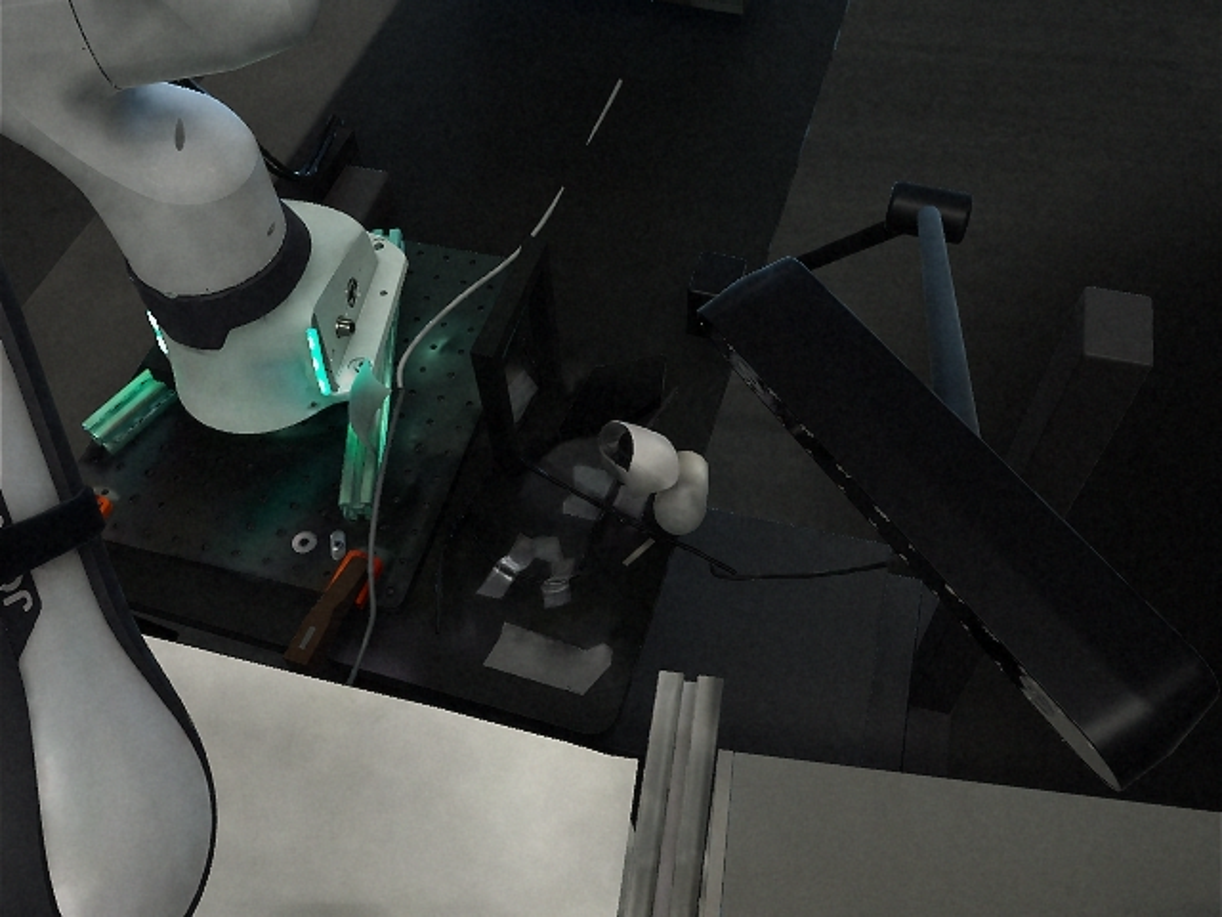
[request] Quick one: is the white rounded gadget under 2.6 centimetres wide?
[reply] No
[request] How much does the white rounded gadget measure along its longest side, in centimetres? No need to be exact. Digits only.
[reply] 10
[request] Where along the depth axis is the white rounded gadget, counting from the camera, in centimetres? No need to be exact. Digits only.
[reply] 84
